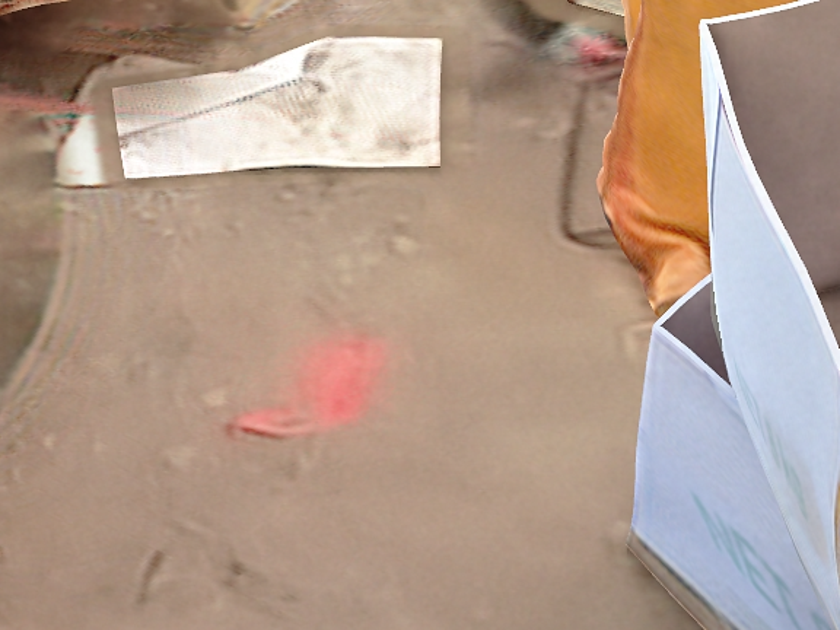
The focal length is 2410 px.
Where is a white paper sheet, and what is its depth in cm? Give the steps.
Location: (286, 101)
Endpoints: (115, 112), (440, 99)
Size in pixels = sqrt((440 - 115)^2 + (112 - 99)^2) = 325 px
Real size ≈ 30.3 cm
Distance = focal length * real size / size in pixels = 2410 * 30.3 / 325 = 224.7 cm
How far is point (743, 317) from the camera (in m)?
1.513
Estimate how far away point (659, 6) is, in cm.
189.6
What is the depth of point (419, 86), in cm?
225.3
